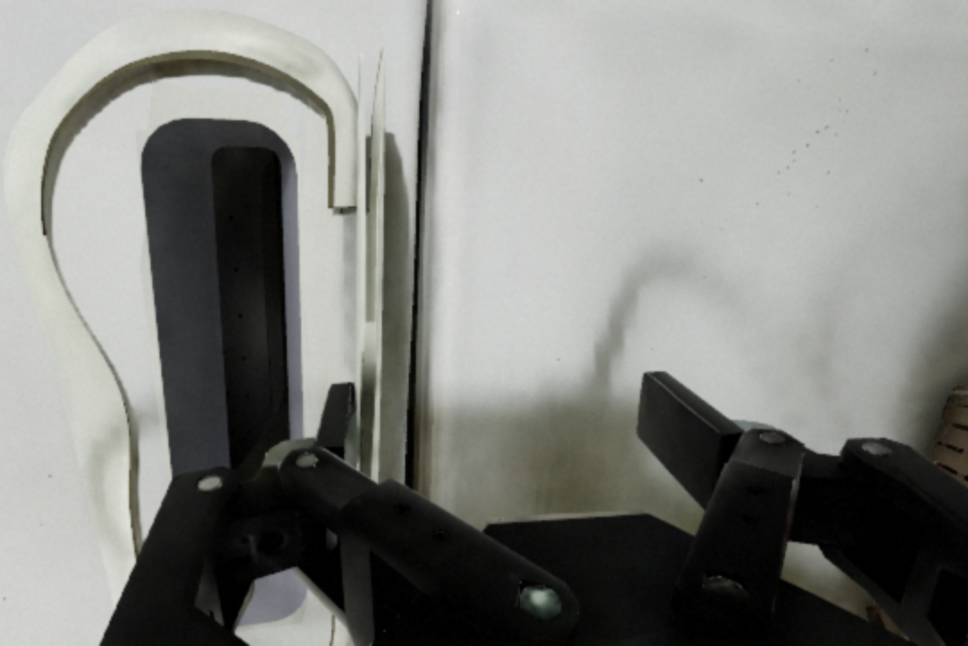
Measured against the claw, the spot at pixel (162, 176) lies left.
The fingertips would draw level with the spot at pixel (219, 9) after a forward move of 3.0 inches.
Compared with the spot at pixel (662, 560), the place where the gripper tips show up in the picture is higher.
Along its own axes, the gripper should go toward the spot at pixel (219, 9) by 3.7 inches to the left and 4.8 inches up.
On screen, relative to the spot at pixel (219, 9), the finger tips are lower.
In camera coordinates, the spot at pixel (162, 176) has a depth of 9.3 inches.
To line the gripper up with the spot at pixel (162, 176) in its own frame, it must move 2.4 inches up.
